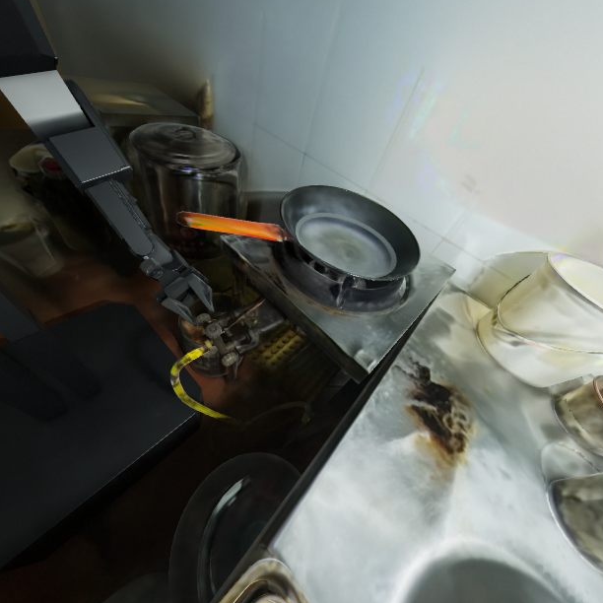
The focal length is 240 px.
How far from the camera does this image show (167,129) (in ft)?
3.126

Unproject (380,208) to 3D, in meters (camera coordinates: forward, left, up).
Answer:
(0.624, -0.205, 0.246)

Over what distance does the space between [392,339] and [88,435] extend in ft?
2.938

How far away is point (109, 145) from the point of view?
0.447 metres

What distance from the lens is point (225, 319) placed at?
19.50 inches

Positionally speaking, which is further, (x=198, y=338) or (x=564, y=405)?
(x=198, y=338)

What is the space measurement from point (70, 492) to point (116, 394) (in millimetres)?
253

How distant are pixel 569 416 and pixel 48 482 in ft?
4.099

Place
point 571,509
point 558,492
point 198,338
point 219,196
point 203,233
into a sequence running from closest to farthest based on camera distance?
point 571,509 < point 558,492 < point 219,196 < point 203,233 < point 198,338

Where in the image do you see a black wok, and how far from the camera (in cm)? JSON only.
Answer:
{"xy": [342, 246], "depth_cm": 56.8}

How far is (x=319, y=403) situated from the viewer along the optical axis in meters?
0.613

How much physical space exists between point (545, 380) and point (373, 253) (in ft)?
1.569

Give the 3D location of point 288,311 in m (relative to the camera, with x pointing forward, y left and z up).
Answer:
(0.485, 0.029, -0.020)

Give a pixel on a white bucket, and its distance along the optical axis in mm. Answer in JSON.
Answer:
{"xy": [569, 333], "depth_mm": 457}

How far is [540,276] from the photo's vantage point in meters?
0.511

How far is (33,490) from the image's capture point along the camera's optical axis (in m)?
0.581

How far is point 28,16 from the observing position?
10.87 inches

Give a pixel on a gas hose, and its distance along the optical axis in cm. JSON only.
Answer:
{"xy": [190, 355], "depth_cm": 43.6}

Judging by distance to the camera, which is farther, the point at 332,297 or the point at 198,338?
the point at 198,338

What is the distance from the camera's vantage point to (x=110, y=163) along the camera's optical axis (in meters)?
0.450
